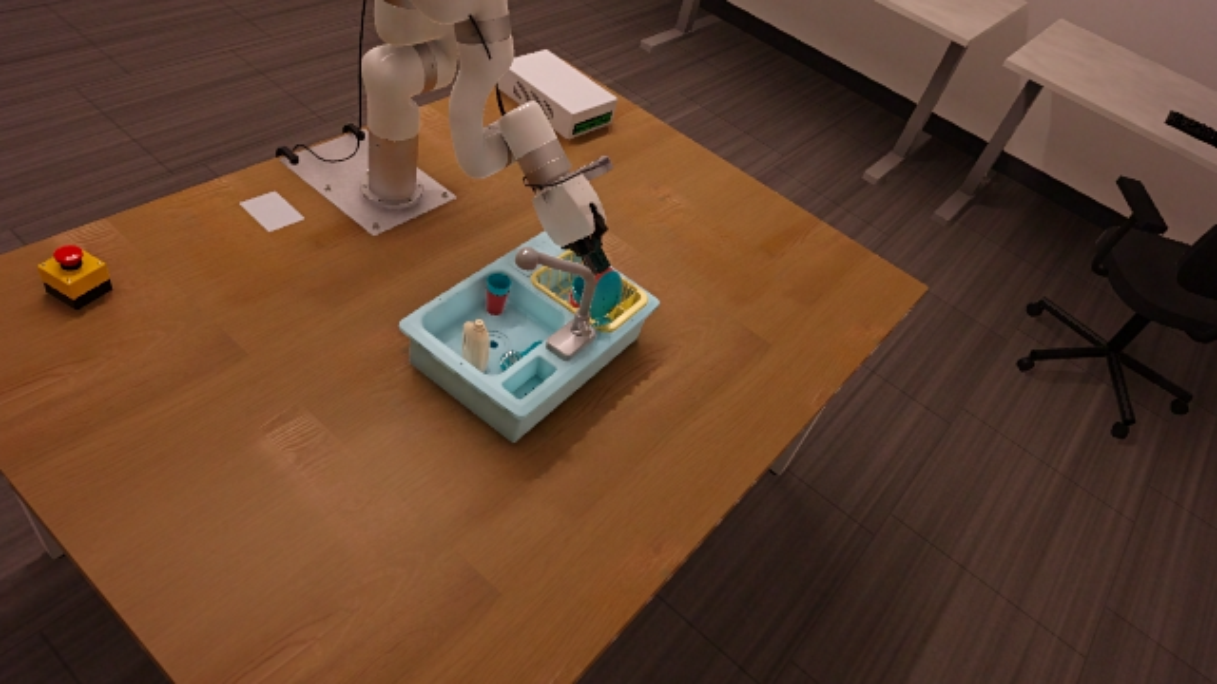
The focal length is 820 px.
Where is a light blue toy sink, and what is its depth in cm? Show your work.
Pixel: (523, 316)
Edges: (481, 269), (580, 385)
Size in the image = √((580 - 481)² + (385 - 269)²) = 153 px
True size ≈ 27.0 cm
Depth = focal length × true size / size in the image = 820 × 27.0 / 153 = 144.7 cm
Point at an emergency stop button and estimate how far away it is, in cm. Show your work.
Pixel: (73, 282)
Edges: (58, 248), (90, 301)
Size in the image = √((90 - 58)² + (301 - 248)²) = 62 px
True size ≈ 9.4 cm
Depth = focal length × true size / size in the image = 820 × 9.4 / 62 = 124.3 cm
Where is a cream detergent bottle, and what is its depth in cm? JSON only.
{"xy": [476, 348], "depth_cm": 131.0}
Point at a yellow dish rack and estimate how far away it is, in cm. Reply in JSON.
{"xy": [617, 314], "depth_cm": 145.0}
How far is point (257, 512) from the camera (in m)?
1.142
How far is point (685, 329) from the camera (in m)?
1.596
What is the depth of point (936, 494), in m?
2.439
